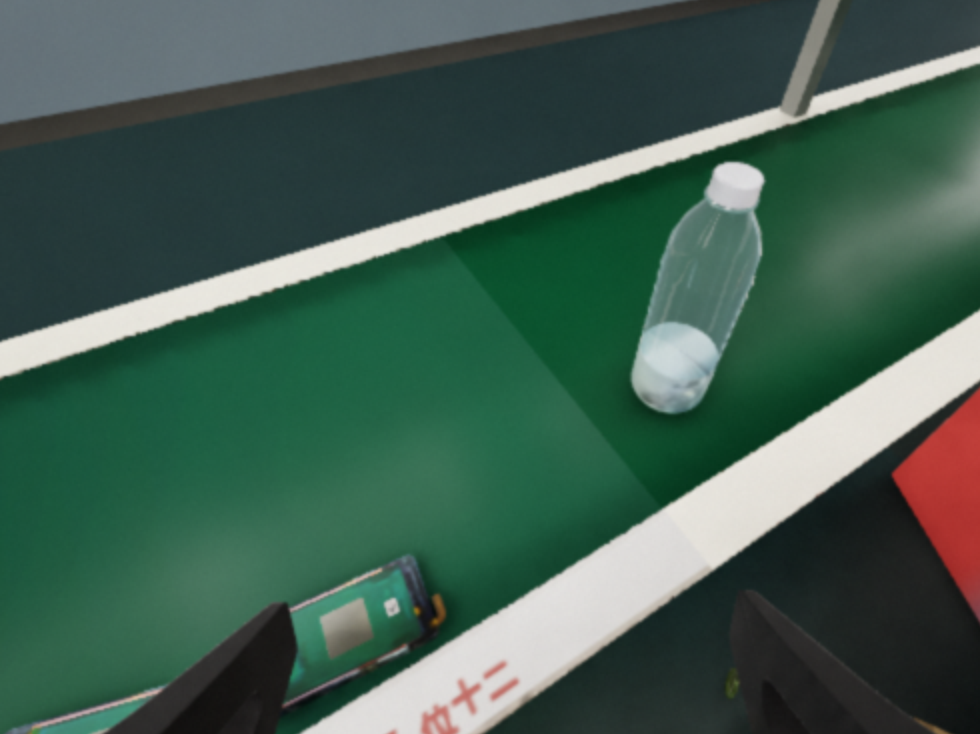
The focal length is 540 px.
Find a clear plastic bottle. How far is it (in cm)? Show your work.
Position in the image: (711, 279)
Edge pixels: (654, 289), (739, 313)
Size in pixels = sqrt((739 - 654)^2 + (313 - 289)^2) = 88 px
True size ≈ 6.2 cm
Depth = focal length * true size / size in pixels = 540 * 6.2 / 88 = 38.0 cm
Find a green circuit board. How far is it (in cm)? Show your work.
Position in the image: (345, 637)
Edge pixels: (327, 590), (368, 673)
Size in pixels = sqrt((368 - 327)^2 + (673 - 590)^2) = 93 px
True size ≈ 5.8 cm
Depth = focal length * true size / size in pixels = 540 * 5.8 / 93 = 33.7 cm
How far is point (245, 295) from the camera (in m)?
0.56
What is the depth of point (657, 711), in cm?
32.3
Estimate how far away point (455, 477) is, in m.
0.42
